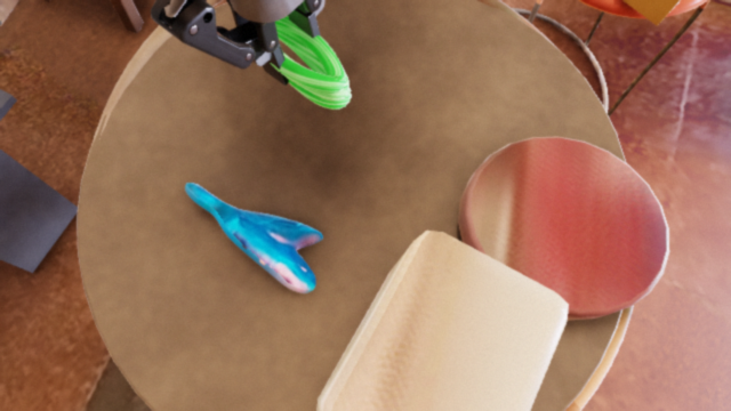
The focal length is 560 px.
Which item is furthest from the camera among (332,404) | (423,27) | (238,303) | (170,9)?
(423,27)

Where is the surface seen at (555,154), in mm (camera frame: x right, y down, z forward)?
(149, -40, 440)

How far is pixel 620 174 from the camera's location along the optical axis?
438mm

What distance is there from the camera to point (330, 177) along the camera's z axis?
47.7 centimetres

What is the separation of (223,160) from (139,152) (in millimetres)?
69

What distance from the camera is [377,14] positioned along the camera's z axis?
536 millimetres

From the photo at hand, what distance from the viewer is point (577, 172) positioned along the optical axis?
43.6 cm

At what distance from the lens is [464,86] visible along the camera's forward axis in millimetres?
504

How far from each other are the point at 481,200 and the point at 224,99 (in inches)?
9.49

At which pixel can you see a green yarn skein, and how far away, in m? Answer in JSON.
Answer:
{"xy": [328, 67], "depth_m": 0.368}

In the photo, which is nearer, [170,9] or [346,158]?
[170,9]

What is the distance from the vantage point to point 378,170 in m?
0.478

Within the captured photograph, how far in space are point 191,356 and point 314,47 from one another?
0.240m

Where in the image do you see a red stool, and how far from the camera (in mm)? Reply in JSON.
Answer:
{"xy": [619, 7], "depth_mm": 679}

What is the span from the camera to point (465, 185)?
46.9cm

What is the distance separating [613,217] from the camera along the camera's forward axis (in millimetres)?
424

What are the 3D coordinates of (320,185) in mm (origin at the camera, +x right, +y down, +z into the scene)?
(-38, -17, 474)

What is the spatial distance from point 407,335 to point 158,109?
30.9cm

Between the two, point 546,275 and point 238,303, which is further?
point 238,303
